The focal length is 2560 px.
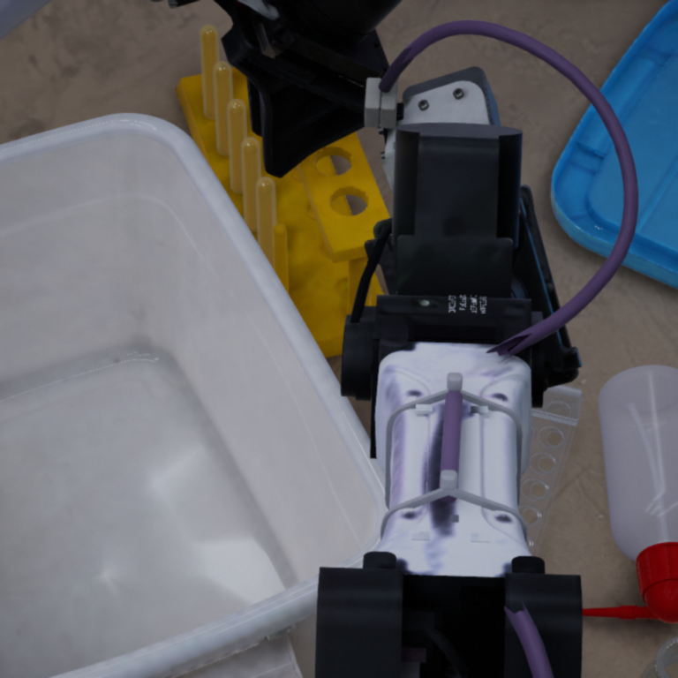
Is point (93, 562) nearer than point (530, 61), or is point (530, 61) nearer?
point (93, 562)

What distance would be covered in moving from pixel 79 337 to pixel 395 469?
547 mm

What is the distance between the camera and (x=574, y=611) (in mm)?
864

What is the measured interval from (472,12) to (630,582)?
0.448 metres

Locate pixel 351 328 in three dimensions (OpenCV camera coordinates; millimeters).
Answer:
(5, -4, 1080)

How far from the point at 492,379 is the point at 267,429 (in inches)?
14.28

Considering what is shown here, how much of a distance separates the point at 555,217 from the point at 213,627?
1.592 ft

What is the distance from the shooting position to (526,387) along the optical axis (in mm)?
1028

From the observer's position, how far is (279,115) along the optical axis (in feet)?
4.603

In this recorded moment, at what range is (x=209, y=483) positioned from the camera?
144.4cm

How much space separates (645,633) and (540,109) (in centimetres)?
39.0

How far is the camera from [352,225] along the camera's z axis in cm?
144.8

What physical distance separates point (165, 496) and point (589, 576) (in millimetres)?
241

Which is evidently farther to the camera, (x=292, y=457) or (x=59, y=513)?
(x=59, y=513)

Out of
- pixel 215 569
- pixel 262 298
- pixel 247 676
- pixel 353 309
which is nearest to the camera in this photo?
pixel 353 309

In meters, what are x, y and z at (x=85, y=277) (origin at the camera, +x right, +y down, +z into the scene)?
(-0.143, -0.035, 1.443)

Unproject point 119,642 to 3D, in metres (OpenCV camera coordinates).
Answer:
(-0.118, 0.164, 1.380)

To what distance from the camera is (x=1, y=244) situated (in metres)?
1.400

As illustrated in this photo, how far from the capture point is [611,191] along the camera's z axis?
157.0 centimetres

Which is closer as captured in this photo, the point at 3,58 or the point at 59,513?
the point at 59,513

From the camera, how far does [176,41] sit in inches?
65.58

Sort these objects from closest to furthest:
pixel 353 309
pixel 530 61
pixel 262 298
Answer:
pixel 353 309 → pixel 262 298 → pixel 530 61

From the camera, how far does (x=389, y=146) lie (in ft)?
4.004
